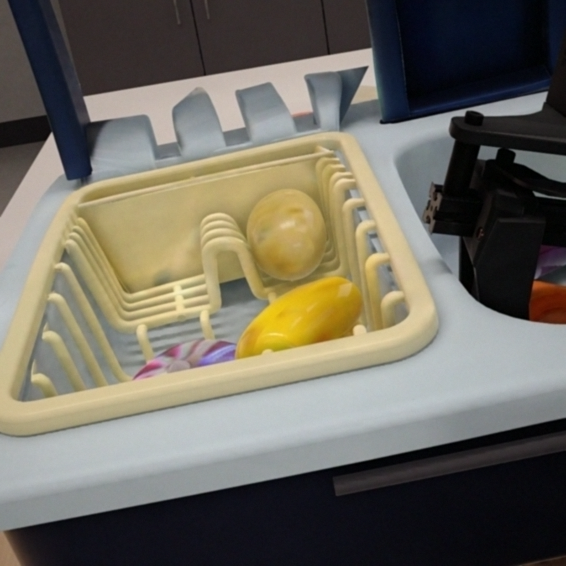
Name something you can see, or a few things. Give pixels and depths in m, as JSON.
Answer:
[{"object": "yellow dish rack", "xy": [170, 250], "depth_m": 0.344}, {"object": "yellow round toy food", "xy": [302, 238], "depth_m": 0.303}]

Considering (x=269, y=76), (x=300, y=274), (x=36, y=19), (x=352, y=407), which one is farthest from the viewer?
(x=269, y=76)

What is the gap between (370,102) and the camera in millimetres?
397

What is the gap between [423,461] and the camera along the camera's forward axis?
0.197 meters

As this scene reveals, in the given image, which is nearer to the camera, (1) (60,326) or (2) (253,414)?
(2) (253,414)

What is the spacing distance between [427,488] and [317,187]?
0.149 m

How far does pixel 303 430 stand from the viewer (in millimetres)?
192

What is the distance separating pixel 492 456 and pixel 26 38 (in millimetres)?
233

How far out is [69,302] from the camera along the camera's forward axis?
1.010 ft

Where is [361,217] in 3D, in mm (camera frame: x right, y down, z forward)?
(24, -20, 286)

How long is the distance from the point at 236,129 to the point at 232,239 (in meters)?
0.098

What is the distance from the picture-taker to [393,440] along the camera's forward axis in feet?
0.632

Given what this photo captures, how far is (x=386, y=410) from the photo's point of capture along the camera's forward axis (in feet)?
0.631

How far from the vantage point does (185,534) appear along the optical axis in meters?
0.217

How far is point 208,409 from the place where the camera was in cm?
20.4

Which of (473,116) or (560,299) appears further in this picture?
(560,299)

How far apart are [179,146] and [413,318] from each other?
0.173 m

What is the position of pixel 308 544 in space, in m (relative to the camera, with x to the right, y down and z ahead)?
(0.006, 0.063, 0.224)
